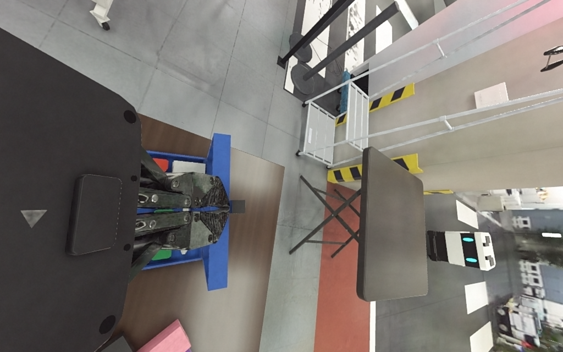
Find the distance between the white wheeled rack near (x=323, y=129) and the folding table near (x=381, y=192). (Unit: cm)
~94 cm
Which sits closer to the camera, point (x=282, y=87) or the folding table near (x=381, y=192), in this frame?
the folding table near (x=381, y=192)
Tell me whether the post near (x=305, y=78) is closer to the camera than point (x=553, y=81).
no
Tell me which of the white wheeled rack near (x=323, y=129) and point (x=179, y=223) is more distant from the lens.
the white wheeled rack near (x=323, y=129)
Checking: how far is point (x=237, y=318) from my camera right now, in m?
~0.34 m
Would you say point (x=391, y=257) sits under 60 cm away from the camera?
no
